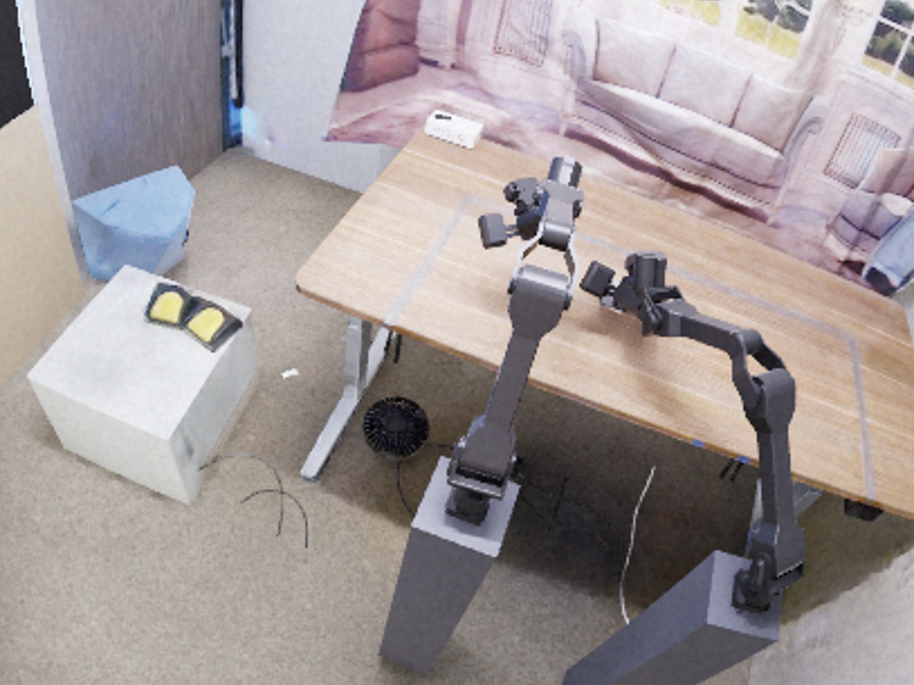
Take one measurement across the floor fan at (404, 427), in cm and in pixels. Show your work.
Actual size ≈ 20.5 cm
Endpoints: (363, 427), (428, 427)
Size in pixels = 428 - 363 = 65 px
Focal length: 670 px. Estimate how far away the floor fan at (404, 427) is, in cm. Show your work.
Distance = focal length * actual size / size in pixels = 670 * 20.5 / 65 = 211.3 cm
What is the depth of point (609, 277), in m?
1.251
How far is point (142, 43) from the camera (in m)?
2.100
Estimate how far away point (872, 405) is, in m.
1.355
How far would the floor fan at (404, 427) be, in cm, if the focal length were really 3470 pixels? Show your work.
Distance = focal length * actual size / size in pixels = 3470 * 20.5 / 65 = 1094.4 cm
